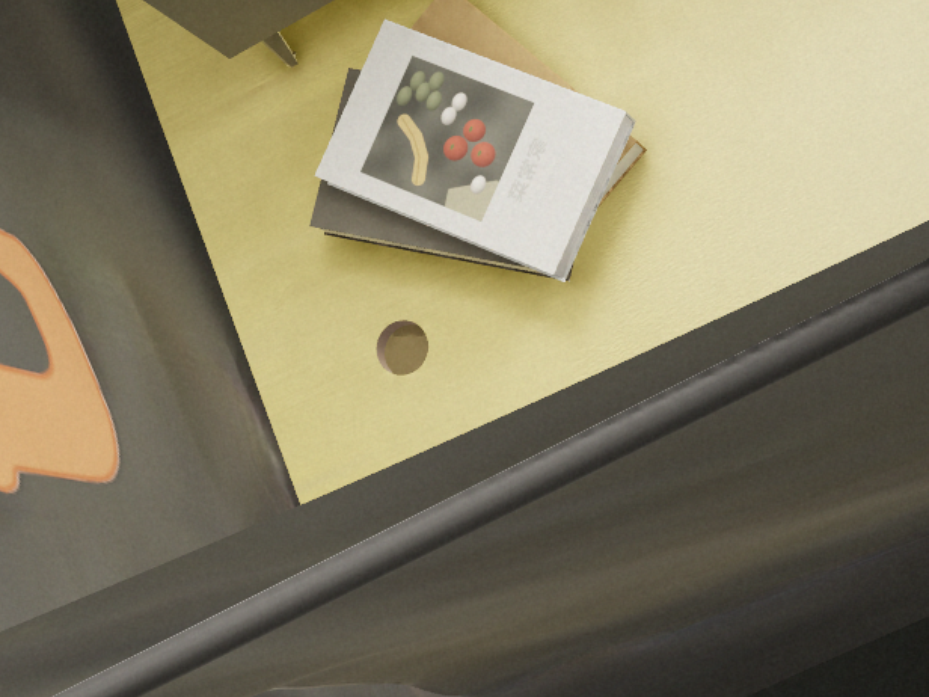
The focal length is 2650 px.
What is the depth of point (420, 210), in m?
2.541
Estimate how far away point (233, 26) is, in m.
2.578
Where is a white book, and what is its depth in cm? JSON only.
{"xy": [463, 113], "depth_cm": 254.2}
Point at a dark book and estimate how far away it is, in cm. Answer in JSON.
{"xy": [338, 213], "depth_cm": 261.2}
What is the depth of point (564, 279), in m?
2.514
